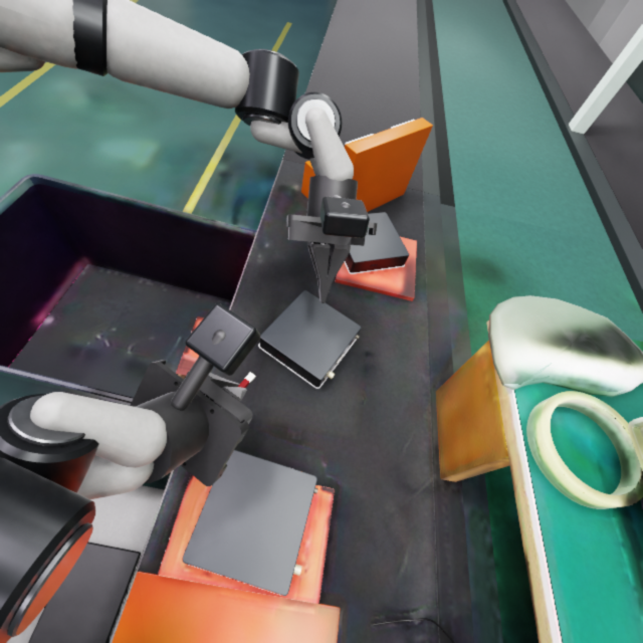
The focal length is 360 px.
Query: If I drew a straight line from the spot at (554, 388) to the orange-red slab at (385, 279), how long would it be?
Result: 30.9 cm
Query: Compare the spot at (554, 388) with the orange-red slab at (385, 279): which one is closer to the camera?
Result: the spot at (554, 388)
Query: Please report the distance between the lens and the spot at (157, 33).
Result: 30.9 cm
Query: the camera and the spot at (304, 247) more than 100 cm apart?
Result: no
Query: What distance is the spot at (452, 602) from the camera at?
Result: 38.1 cm
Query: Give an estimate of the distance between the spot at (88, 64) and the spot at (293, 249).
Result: 35.8 cm
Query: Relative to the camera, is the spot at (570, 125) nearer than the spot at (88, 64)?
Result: no
